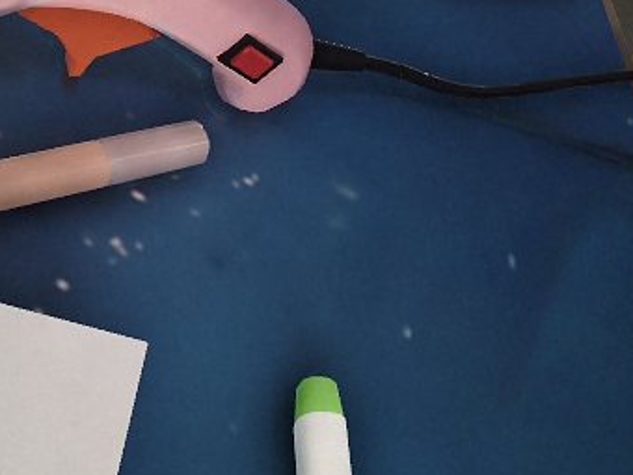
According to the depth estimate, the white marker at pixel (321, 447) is 0.20 m from the camera.
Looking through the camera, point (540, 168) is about 0.30 m away.
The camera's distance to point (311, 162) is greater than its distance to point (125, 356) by 0.10 m.
